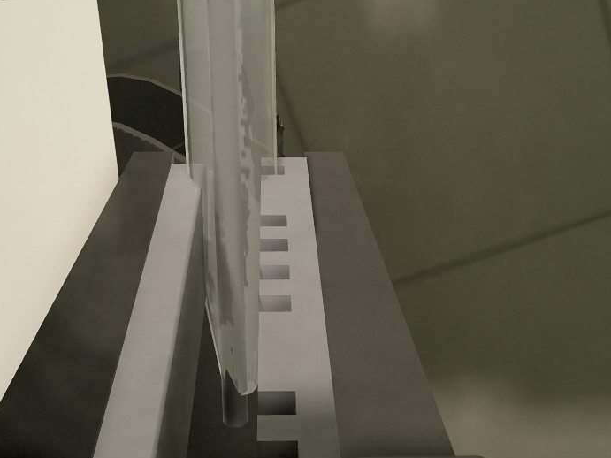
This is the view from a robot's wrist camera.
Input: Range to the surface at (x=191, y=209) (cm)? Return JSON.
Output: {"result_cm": 6.7}
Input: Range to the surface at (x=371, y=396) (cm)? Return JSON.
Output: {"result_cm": 4.6}
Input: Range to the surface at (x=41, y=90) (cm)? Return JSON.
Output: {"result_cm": 9.1}
